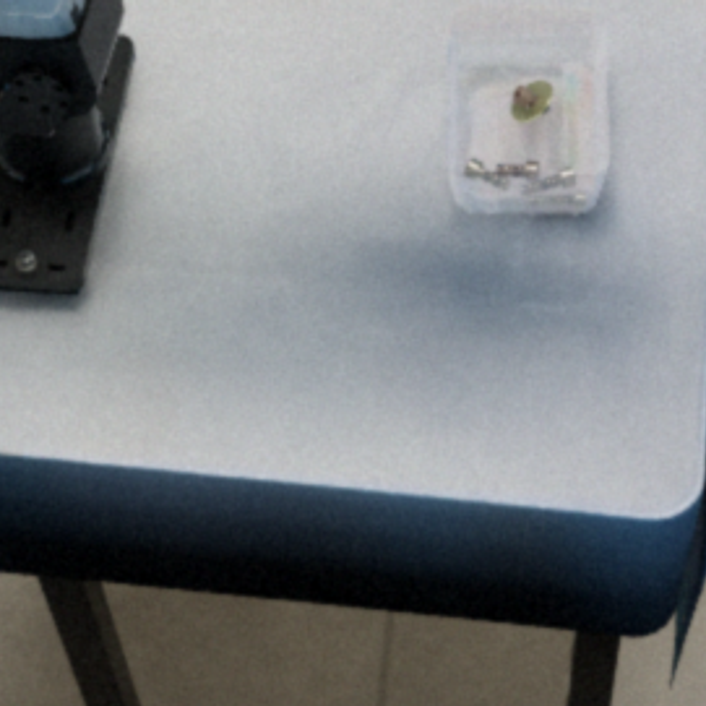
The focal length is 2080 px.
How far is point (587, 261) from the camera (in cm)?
129.9
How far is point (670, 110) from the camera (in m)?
1.365
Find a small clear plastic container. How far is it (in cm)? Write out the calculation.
Pixel: (532, 53)
Edges: (448, 109), (608, 109)
Apparent size = 608 - 448 = 160 px
True size: about 10.5 cm
Distance from the camera = focal length * true size / apparent size = 2080 * 10.5 / 160 = 136.5 cm
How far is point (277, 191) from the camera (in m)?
1.324
